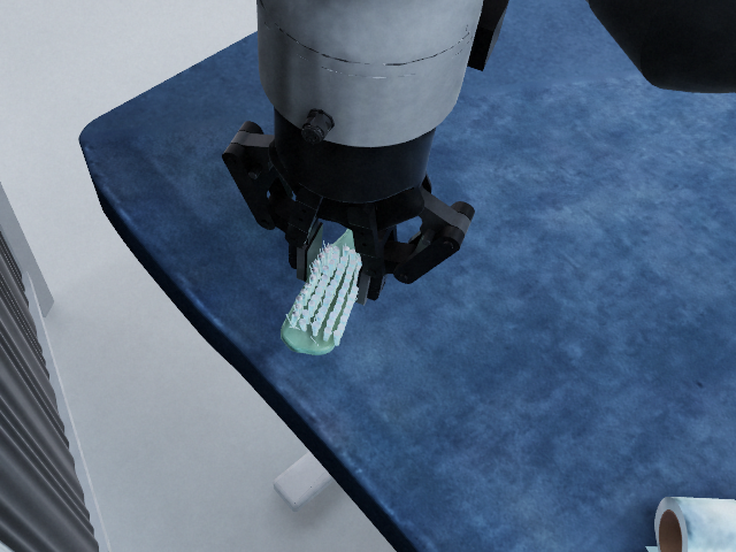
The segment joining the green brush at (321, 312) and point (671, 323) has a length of 0.266 meters.
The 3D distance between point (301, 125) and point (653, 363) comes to 0.344 meters.
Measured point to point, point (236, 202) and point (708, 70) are 0.406 meters apart.
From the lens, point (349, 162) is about 0.354 meters away.
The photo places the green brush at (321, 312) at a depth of 0.472 meters.
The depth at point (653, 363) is 0.568 meters.
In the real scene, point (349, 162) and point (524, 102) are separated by 0.370 meters, point to point.
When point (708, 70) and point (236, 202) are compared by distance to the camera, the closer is point (708, 70).
